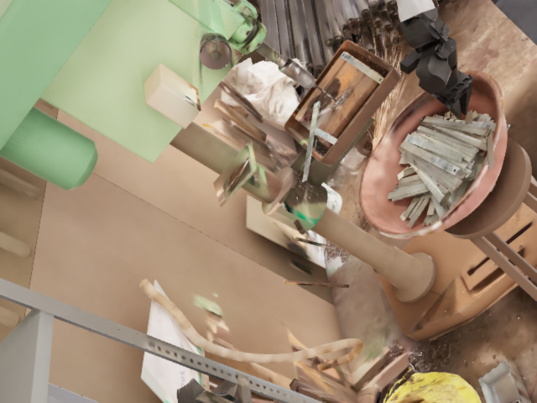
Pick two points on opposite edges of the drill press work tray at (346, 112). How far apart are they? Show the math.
True size ~ 33.8 cm
Opposite edges: (305, 149), (376, 55)
Apparent size = sqrt((376 - 305)**2 + (149 - 55)**2) = 118 px
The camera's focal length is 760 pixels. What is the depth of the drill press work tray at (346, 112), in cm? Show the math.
Depth = focal length * true size / apparent size = 760 * 33.8 / 118 = 217.7 cm
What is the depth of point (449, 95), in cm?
171.9
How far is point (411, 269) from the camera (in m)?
2.62
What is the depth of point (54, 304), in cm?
145.5
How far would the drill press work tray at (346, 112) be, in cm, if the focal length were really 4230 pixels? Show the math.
Depth = focal length * true size / apparent size = 4230 * 33.8 / 118 = 1211.6 cm
